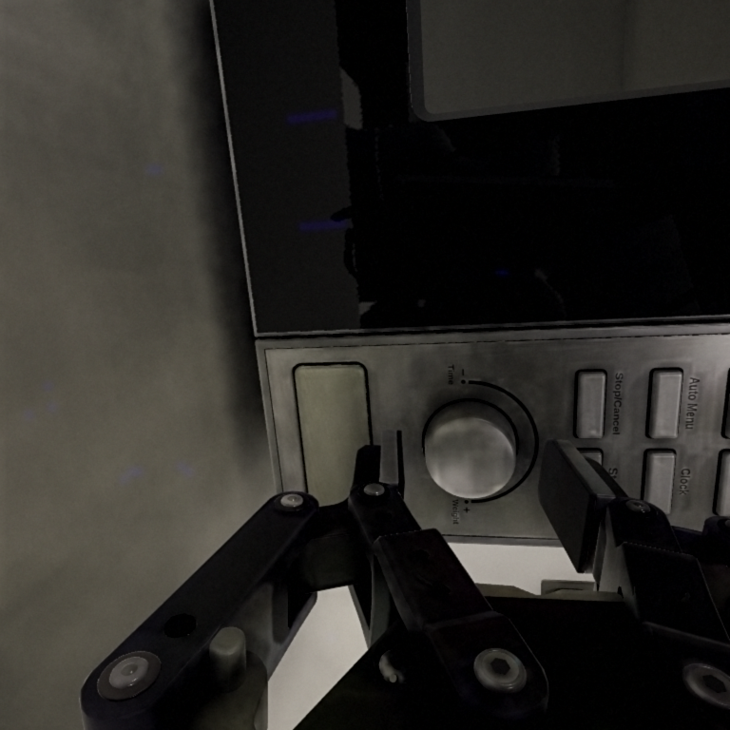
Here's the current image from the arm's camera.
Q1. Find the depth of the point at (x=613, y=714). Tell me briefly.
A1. 6.7 cm from the camera.

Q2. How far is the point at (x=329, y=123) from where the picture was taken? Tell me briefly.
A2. Around 15.6 cm.

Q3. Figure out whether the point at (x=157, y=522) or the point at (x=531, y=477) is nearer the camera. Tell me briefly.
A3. the point at (x=157, y=522)

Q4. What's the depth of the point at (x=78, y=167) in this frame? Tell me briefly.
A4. About 12.0 cm from the camera.

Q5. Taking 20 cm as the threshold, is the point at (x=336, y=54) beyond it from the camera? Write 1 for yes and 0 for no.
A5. 0

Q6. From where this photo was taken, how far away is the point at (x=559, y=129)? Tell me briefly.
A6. Approximately 14.5 cm.

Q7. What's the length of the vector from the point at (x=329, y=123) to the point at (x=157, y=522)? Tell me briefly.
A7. Approximately 12.9 cm.

